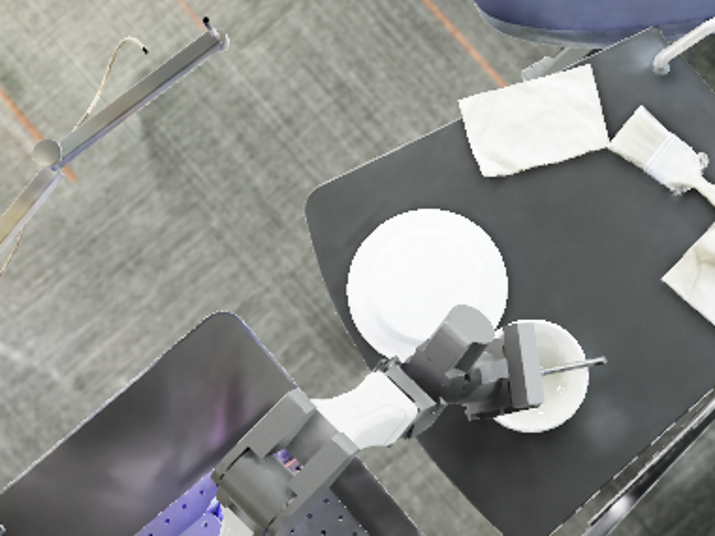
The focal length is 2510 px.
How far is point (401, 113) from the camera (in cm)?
380.0
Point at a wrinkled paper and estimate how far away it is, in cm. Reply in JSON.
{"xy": [505, 141], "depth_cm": 305.3}
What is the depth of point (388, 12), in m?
3.841
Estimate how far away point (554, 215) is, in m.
3.033
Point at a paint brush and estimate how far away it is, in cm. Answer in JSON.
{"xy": [683, 166], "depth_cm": 302.4}
